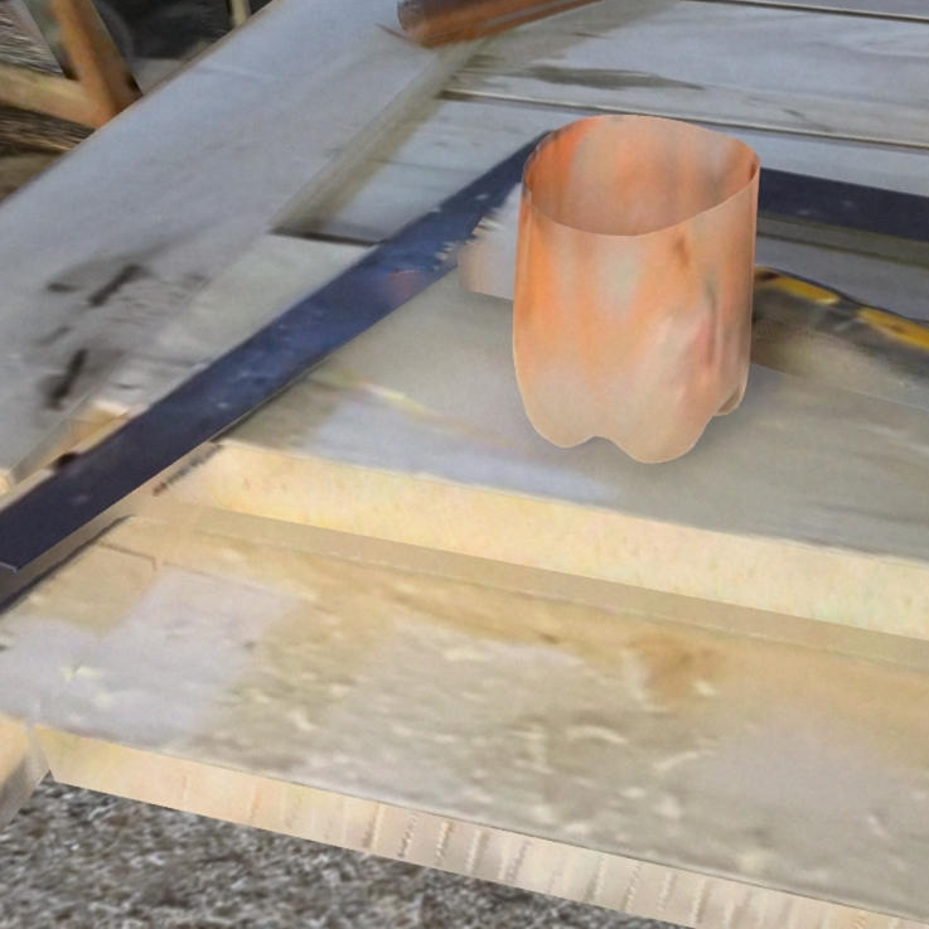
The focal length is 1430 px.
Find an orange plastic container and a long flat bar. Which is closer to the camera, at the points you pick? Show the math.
Orange plastic container: at (642, 310), depth ≈ 49.0 cm
Long flat bar: at (286, 357), depth ≈ 59.5 cm
Compare the depths: 49.0 < 59.5
Answer: orange plastic container
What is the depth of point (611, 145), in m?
0.554
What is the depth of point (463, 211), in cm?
69.9
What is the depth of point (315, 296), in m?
0.634
